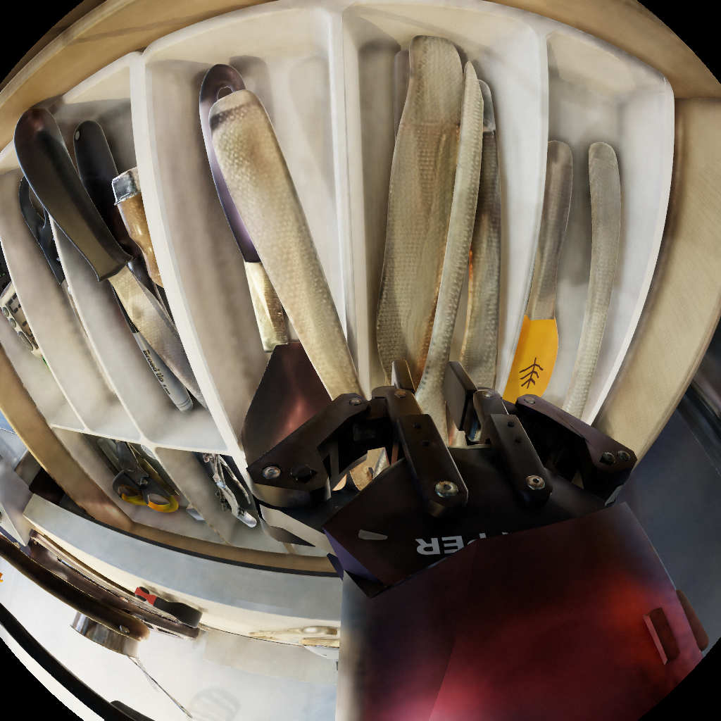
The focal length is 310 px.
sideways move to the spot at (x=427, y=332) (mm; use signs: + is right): 7
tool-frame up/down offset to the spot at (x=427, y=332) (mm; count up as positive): 15
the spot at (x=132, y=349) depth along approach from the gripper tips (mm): 40
